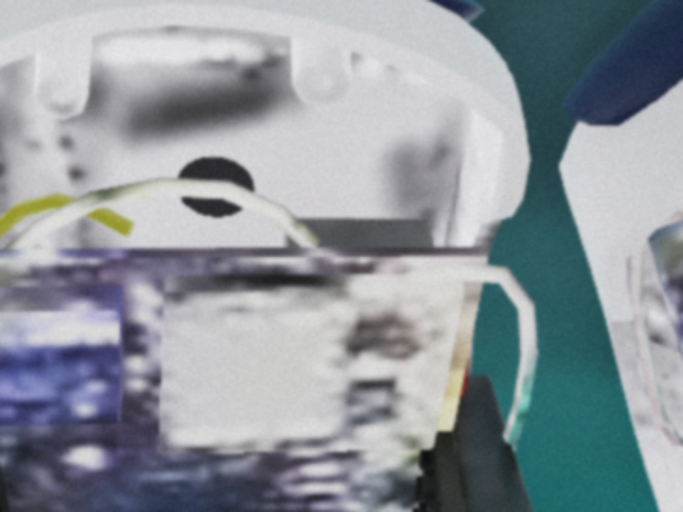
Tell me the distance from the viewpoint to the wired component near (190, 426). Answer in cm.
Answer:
11.7cm
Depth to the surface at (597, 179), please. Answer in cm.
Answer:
13.7cm
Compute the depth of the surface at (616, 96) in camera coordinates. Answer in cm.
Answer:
13.8cm
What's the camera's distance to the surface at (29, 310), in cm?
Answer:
10.3cm
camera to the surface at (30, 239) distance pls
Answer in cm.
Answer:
10.4cm
